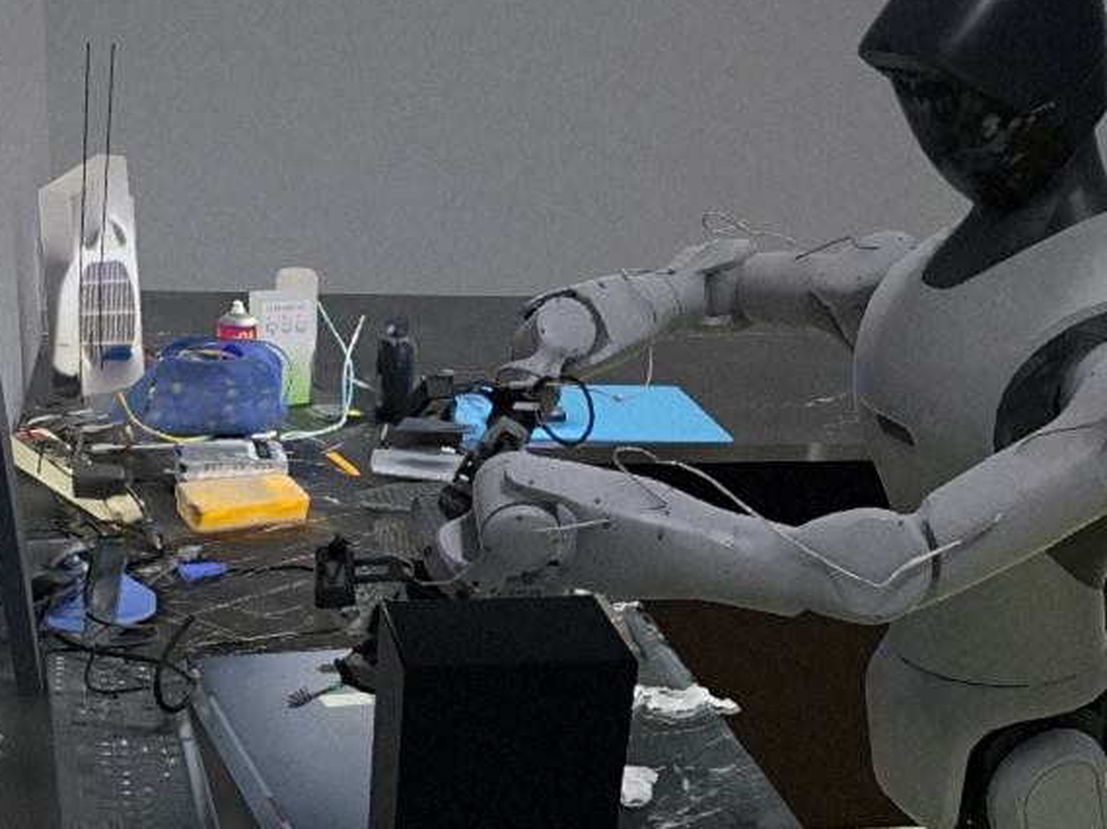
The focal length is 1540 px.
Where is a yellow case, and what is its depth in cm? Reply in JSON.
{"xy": [249, 497], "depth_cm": 214.2}
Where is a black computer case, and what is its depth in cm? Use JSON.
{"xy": [541, 756], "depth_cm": 118.2}
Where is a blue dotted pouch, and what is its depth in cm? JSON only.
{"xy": [164, 397], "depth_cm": 243.0}
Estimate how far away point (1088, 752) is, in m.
1.63
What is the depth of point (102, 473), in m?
2.10
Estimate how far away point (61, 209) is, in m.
2.42
